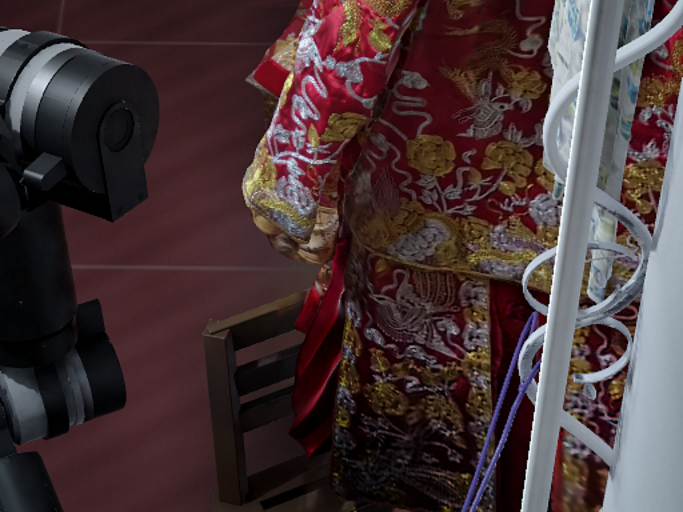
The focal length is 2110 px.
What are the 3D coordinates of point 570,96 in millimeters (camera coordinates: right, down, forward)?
(172, -120, 1590)

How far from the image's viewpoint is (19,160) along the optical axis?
6.154 feet

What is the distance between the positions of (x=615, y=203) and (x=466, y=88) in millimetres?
297

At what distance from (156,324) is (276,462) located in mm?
363

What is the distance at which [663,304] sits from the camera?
64.45 inches

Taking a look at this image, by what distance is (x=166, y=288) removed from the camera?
3.692 metres

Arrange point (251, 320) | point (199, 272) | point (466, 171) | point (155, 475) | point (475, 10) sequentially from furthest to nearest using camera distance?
1. point (199, 272)
2. point (155, 475)
3. point (251, 320)
4. point (466, 171)
5. point (475, 10)

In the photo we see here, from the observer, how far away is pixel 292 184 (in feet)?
6.685

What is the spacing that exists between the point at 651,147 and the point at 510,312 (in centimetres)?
26.3

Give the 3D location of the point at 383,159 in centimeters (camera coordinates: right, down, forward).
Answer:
(4.0, -9.3, 202.6)

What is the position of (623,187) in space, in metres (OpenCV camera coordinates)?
(0.266, -0.065, 1.991)

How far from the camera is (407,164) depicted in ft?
6.616

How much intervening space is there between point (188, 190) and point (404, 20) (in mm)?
2009

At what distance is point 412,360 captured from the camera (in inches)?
86.10

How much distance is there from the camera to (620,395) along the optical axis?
84.86 inches

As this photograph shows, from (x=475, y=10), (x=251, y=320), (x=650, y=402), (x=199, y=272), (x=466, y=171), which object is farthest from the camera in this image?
(x=199, y=272)

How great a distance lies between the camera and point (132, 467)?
3424 millimetres

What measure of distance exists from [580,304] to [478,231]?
13.7 centimetres

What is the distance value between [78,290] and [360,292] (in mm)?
1603

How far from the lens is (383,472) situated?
231.3 cm

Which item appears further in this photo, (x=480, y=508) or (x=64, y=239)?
(x=480, y=508)

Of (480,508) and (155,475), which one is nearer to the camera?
(480,508)
